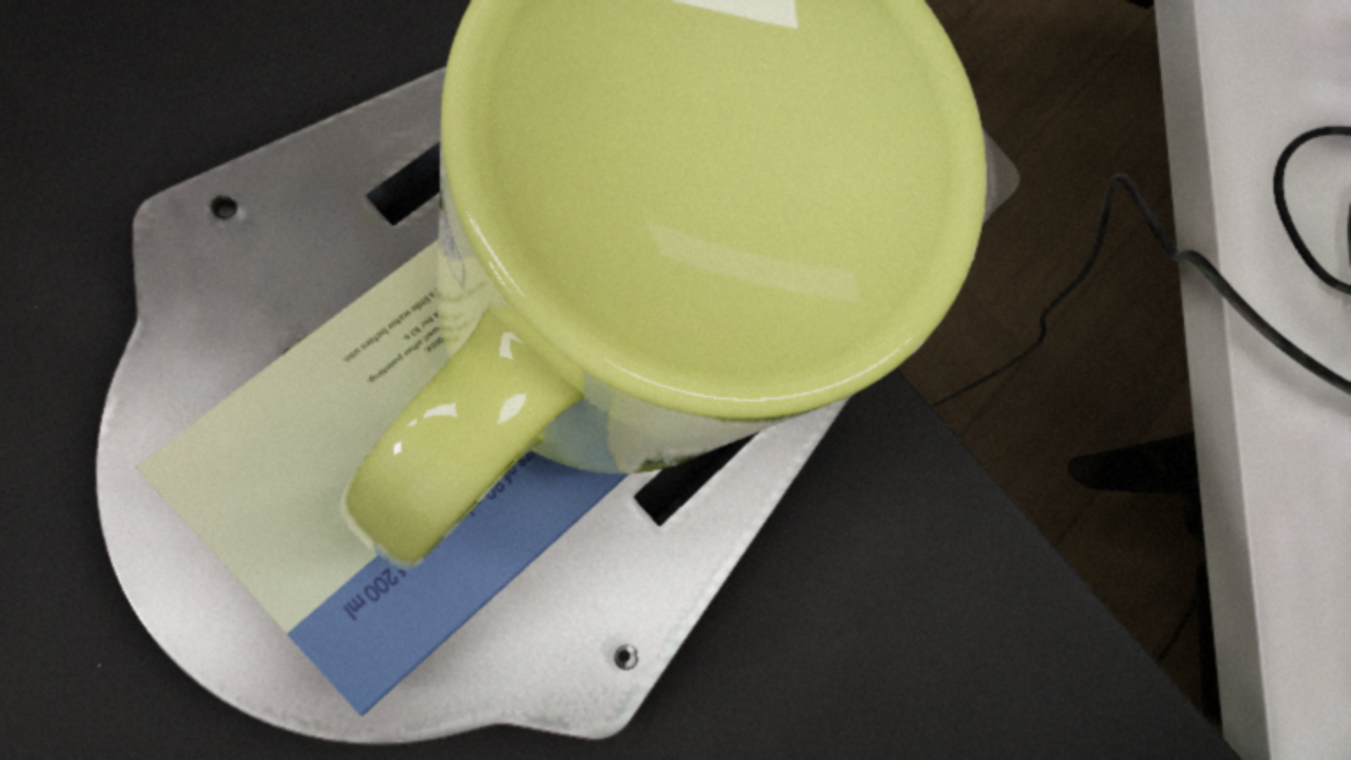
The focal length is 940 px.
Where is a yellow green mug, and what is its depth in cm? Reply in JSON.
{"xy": [671, 285], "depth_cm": 13.4}
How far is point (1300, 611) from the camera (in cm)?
36.4
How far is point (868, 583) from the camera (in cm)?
30.0
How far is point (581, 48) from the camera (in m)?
0.137
